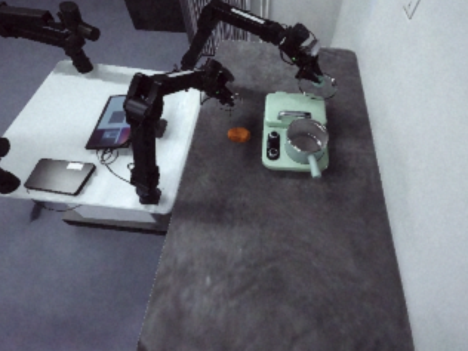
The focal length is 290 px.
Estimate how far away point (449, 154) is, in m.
0.735
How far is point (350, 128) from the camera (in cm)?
127.8
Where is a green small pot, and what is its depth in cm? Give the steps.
Location: (307, 148)
Endpoints: (301, 164), (310, 118)
Span in pixels = sqrt((310 - 301)^2 + (164 - 118)^2) = 47 px
True span: about 18.5 cm
Distance from the camera = focal length * true span / span in pixels = 290 * 18.5 / 47 = 114.1 cm
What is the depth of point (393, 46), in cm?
112.7
